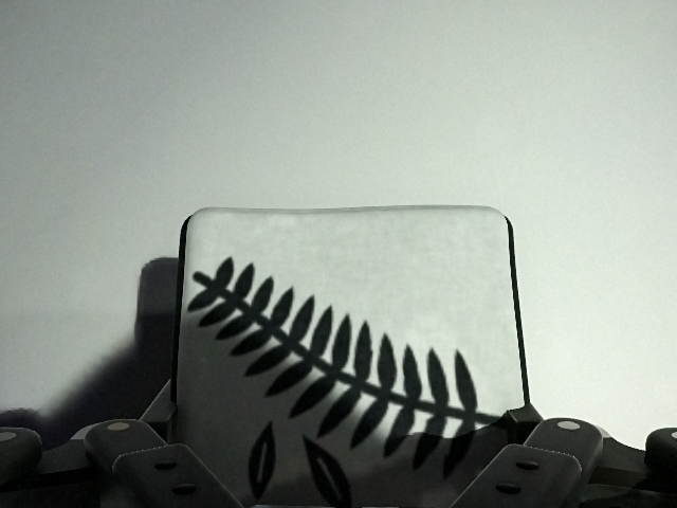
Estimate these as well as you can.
- Can you tell if the spot at pixel 483,74 is more than 20 cm away from the camera?
- Yes.
- How far into the scene is the spot at pixel 69,91, counting from the camera (centimetres)?
- Approximately 27.0 cm.
- Between the spot at pixel 52,490 and the spot at pixel 321,142, what's closest to the camera?
- The spot at pixel 52,490.
- What's the distance from my viewpoint to the spot at pixel 538,382 (centimetres)?
- Approximately 23.1 cm.
